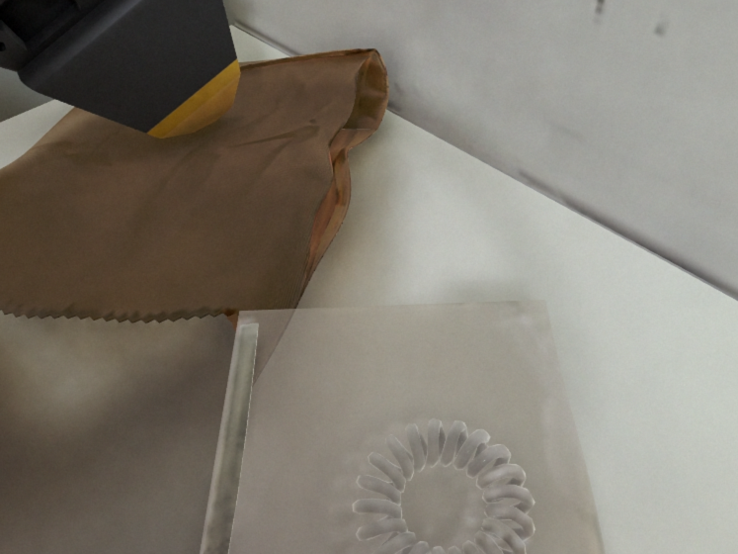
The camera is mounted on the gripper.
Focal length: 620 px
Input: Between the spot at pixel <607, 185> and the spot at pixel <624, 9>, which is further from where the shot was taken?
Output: The spot at pixel <607, 185>
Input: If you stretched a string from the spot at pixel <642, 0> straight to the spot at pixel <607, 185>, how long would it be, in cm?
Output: Approximately 6.4 centimetres
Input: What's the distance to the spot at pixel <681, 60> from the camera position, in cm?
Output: Approximately 17.7 centimetres
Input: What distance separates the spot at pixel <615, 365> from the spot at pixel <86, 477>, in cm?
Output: Approximately 15.5 centimetres
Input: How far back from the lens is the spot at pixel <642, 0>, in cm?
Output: Approximately 17.5 centimetres
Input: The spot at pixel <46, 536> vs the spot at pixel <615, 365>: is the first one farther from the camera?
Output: No
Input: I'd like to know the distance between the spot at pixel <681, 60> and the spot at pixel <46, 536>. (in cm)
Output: Approximately 21.4 centimetres
